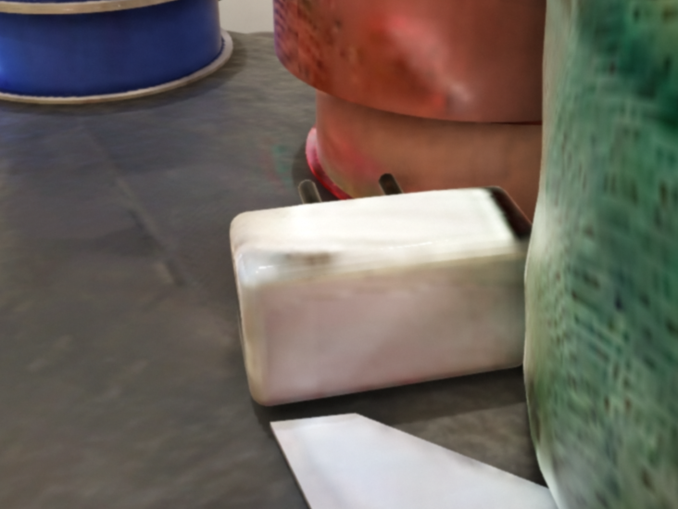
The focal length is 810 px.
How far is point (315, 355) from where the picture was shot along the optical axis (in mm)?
135

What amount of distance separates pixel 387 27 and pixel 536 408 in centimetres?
8.1

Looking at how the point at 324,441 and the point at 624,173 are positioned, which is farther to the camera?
the point at 324,441

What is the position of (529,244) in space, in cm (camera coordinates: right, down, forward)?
(3.1, -0.2, 13.0)

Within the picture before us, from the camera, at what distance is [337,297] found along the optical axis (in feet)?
0.42

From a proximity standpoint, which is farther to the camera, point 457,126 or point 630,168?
point 457,126

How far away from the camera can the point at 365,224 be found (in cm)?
13.5

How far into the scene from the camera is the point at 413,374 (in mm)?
142

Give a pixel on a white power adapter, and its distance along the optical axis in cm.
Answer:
[332, 300], 12.9 cm

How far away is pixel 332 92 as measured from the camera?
176 mm

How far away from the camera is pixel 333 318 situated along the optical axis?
131 millimetres

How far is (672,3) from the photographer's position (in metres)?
0.07

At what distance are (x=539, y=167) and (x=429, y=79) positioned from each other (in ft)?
0.11

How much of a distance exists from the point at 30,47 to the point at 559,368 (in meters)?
0.20

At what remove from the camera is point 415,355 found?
0.14m

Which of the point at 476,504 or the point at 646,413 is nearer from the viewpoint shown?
the point at 646,413

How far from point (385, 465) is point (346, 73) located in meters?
0.08

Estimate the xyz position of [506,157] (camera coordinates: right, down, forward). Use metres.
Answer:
(0.036, -0.021, 0.174)
